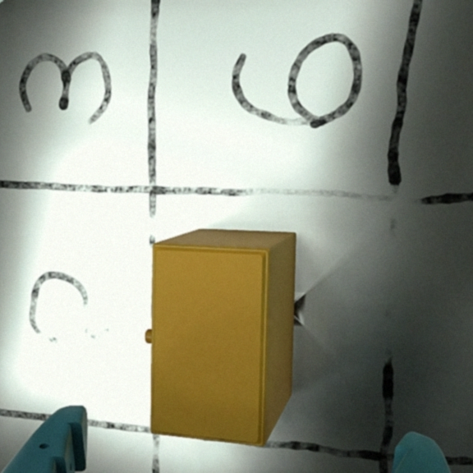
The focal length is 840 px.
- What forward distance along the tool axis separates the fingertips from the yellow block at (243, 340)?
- 0.010 m.
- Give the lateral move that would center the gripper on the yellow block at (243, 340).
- Right by 0.015 m.
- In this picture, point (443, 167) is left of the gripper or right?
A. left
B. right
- B. right
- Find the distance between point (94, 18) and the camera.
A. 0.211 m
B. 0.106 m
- A. 0.211 m
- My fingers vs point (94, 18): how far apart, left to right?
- Left by 0.018 m.
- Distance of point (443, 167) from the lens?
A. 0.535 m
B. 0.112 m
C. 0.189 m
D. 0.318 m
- C. 0.189 m
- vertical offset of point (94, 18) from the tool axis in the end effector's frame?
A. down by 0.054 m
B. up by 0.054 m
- B. up by 0.054 m
